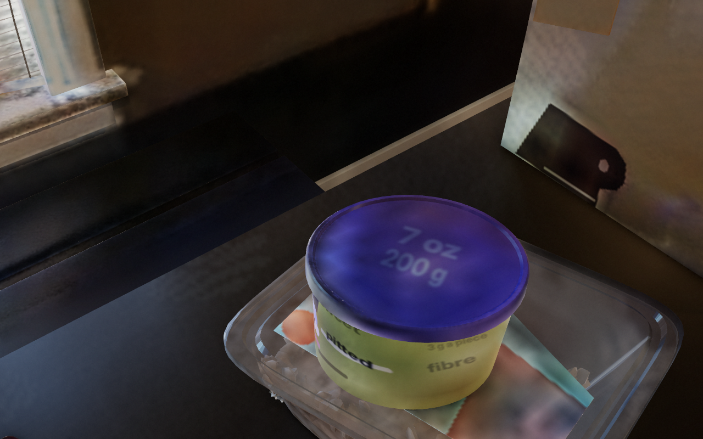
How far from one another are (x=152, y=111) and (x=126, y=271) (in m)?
0.328

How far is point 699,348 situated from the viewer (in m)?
0.434

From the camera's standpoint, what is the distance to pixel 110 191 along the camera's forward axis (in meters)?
0.952

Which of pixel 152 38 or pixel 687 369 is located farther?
pixel 152 38

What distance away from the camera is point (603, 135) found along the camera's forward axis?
0.475 m

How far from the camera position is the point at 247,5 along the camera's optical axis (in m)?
1.087

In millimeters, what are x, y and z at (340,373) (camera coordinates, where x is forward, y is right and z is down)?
(323, -5, 70)

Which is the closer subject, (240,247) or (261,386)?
(261,386)

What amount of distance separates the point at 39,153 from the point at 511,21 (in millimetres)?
1045

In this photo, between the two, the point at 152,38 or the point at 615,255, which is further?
the point at 152,38

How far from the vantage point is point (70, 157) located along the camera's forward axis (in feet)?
3.415

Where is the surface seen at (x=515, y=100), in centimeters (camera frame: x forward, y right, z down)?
(52.6, 12.2, -8.9)

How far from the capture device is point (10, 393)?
1.290 feet

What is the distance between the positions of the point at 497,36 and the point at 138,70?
2.832 ft

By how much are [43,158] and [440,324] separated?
0.880 m

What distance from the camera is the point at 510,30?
63.00 inches

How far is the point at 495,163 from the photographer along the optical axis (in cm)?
54.8

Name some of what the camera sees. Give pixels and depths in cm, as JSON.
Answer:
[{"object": "round food container", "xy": [463, 285], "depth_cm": 29.7}]
